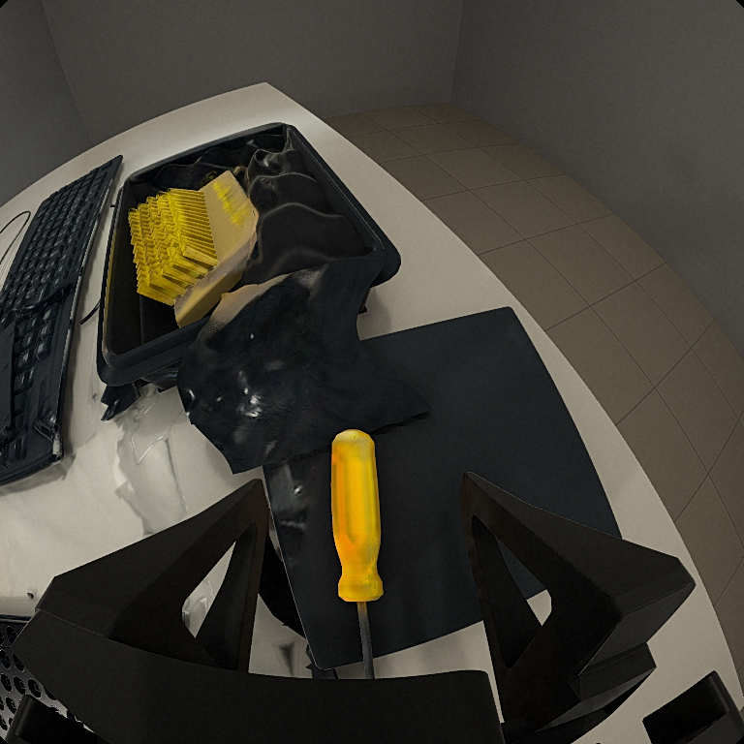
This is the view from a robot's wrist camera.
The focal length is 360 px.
In the gripper's camera frame, the direction toward the yellow brush at (178, 249) is up.
The picture puts the yellow brush at (178, 249) at a depth of 19.5 cm.
The gap from the gripper tips to the point at (58, 451) is around 20.6 cm.
